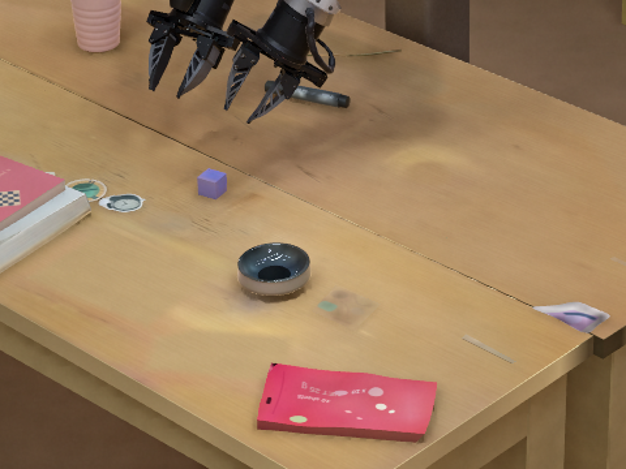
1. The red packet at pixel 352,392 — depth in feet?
10.2ft
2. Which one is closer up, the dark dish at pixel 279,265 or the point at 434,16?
The dark dish at pixel 279,265
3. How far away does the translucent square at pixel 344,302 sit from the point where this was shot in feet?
10.8ft
